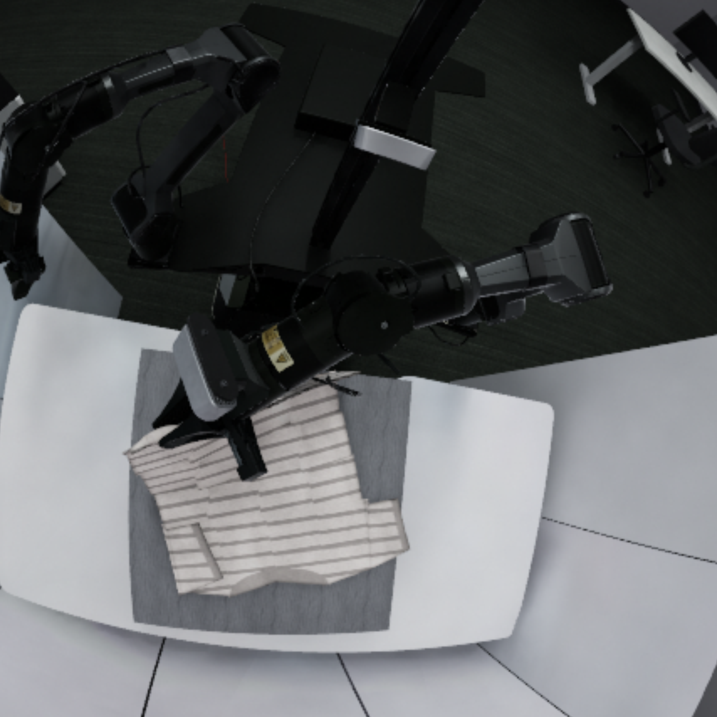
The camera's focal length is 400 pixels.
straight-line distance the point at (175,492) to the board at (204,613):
0.218 m
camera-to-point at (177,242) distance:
0.673 m
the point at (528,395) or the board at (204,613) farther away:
the point at (528,395)
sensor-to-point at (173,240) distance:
0.662 m
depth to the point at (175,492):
0.545 m
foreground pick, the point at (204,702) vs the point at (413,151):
the point at (413,151)
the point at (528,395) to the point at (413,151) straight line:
0.912 m
